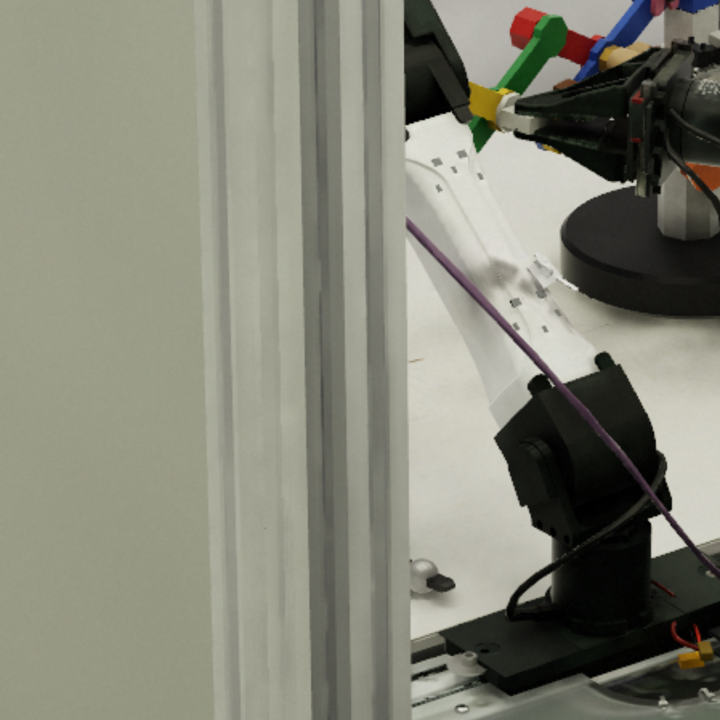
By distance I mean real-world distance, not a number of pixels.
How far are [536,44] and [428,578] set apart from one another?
0.46 m

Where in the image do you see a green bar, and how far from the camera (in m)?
(531, 55), 3.343 m

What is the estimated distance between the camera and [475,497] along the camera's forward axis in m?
3.21

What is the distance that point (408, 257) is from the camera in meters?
3.58

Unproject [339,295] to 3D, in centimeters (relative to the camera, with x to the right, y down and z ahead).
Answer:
(-1.1, -3.3, 247.3)

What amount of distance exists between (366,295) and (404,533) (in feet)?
0.45

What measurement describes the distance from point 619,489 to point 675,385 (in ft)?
1.25

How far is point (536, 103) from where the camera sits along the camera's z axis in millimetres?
3307

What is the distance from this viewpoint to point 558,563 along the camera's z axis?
295.5 cm

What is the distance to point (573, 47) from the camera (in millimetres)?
3387

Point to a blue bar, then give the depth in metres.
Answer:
(626, 36), 3.415 metres

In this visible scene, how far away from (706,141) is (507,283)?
1.136 feet

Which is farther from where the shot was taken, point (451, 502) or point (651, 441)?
point (451, 502)

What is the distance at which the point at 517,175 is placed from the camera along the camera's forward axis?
372.7 cm

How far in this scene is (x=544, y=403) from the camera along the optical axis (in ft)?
9.70

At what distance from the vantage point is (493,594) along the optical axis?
308.4cm

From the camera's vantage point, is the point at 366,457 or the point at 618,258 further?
the point at 618,258

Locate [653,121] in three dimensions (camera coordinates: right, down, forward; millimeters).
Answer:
(199, -162, 3284)

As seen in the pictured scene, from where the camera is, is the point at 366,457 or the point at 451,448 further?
the point at 451,448
